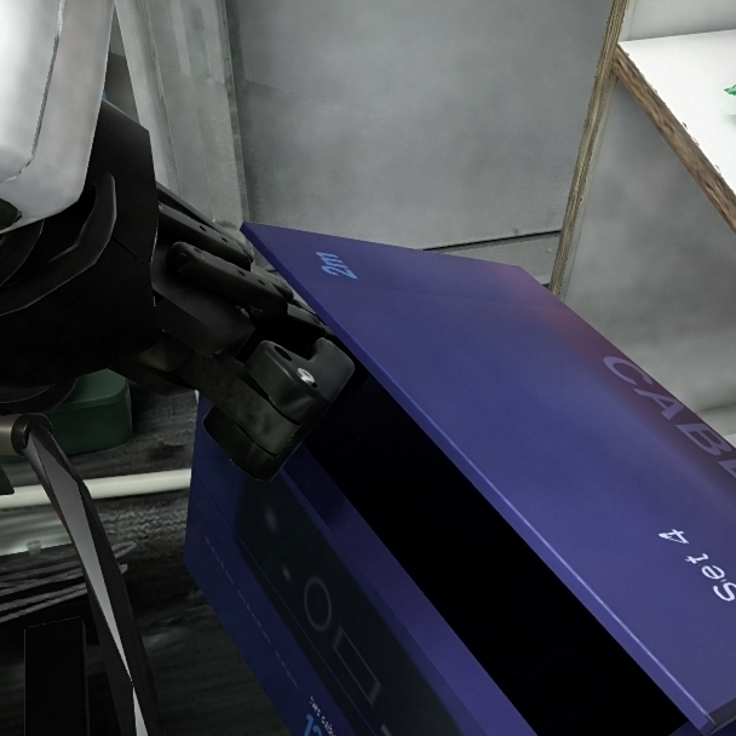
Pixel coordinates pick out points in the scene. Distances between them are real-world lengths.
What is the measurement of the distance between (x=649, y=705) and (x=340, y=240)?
206mm

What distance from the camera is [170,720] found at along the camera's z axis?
4.267 feet

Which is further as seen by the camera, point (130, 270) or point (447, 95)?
point (447, 95)

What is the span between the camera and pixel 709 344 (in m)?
0.59

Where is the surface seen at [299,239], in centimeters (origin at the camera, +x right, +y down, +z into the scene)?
(-2.0, -3.8, 27.6)

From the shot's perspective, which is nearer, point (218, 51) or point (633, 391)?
point (633, 391)

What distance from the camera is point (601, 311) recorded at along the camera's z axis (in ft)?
1.78

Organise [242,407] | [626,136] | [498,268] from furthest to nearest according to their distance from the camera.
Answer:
[626,136], [498,268], [242,407]

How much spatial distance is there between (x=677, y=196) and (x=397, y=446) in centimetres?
22.1

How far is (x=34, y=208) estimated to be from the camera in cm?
13.1

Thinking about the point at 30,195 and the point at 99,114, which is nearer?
the point at 30,195

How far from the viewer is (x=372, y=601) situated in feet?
0.80

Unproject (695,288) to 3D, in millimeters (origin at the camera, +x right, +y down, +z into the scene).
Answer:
(193, -47, 547)

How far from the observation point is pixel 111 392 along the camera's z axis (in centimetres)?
149.2

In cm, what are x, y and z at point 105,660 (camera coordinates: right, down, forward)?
(-3.8, 4.2, 13.4)

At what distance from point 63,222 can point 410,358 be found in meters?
0.09

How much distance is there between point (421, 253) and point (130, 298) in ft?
0.45

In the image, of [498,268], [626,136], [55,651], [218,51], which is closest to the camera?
[498,268]

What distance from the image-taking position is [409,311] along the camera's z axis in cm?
26.8

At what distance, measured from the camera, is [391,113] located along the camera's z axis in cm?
165.5

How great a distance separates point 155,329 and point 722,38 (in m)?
0.31

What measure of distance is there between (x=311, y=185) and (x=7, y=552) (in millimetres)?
827

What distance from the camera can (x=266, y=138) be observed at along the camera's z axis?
164.2 cm
